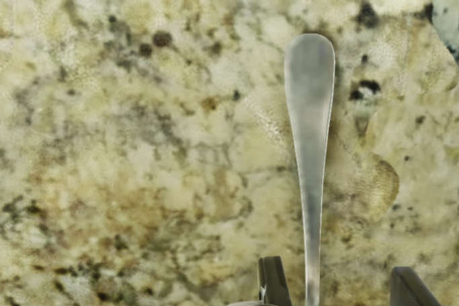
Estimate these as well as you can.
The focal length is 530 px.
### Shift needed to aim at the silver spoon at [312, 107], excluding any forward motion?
left by 0.1 centimetres and up by 5.2 centimetres

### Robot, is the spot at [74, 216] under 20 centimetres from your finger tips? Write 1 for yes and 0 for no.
1

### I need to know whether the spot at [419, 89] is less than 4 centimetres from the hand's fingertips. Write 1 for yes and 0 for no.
0

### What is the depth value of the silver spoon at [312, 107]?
21.2 centimetres

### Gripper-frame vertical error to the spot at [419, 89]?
up by 5.9 centimetres

